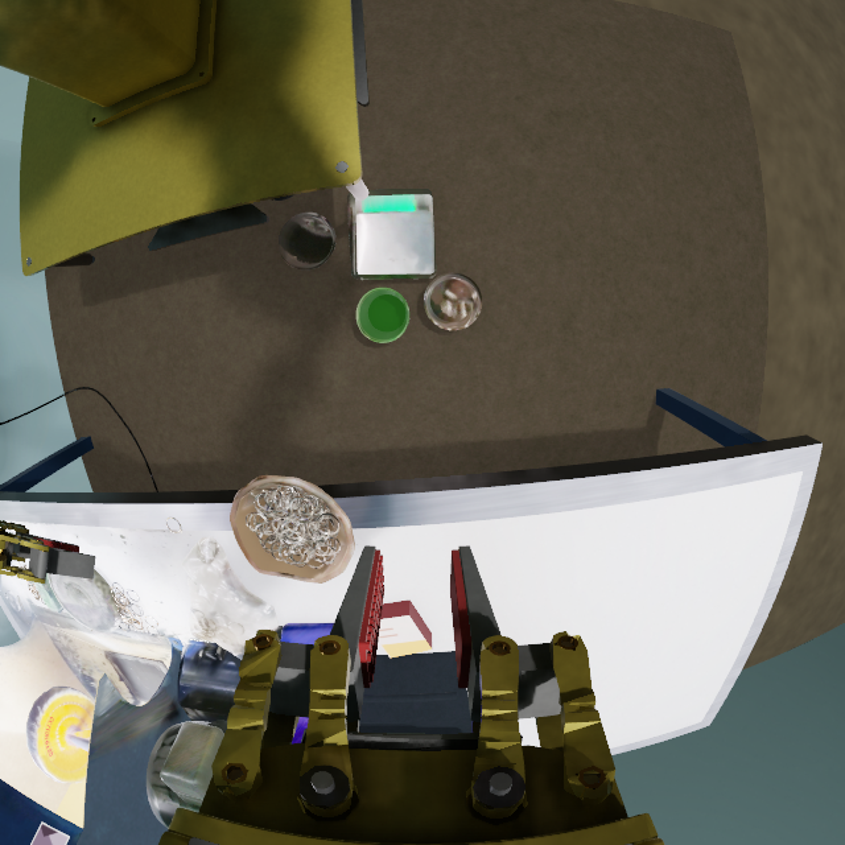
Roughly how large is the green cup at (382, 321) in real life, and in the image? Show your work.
Real size ≈ 8.6 cm
Opposite edges: (382, 287), (382, 342)
Size in the image = 342 - 287 = 55 px
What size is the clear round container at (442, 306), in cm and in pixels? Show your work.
Real size ≈ 9.1 cm
Opposite edges: (452, 271), (452, 329)
Size in the image = 329 - 271 = 58 px
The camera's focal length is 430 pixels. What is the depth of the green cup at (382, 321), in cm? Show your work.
Distance from the camera = focal length * real size / size in the image = 430 * 8.6 / 55 = 67.2 cm
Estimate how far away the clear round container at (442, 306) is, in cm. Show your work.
Distance from the camera = focal length * real size / size in the image = 430 * 9.1 / 58 = 67.5 cm
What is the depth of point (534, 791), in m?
0.066
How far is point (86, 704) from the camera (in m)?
0.407
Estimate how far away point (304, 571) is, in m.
0.360
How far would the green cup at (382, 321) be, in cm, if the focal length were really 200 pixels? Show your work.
Distance from the camera = focal length * real size / size in the image = 200 * 8.6 / 55 = 31.3 cm
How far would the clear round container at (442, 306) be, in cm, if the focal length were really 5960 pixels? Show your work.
Distance from the camera = focal length * real size / size in the image = 5960 * 9.1 / 58 = 935.1 cm
